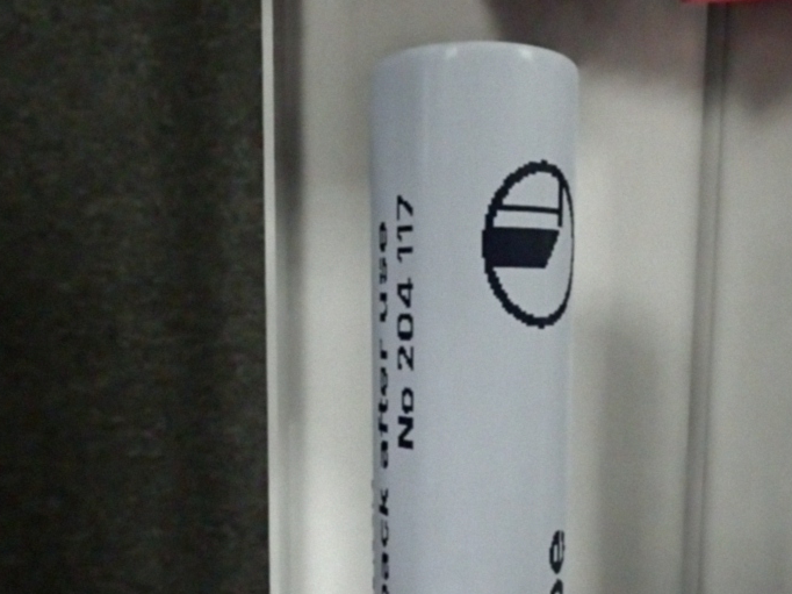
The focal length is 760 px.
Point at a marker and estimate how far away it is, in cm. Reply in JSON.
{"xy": [501, 219], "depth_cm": 6.1}
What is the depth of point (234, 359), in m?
0.745
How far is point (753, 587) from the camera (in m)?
0.111
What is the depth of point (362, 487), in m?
0.111
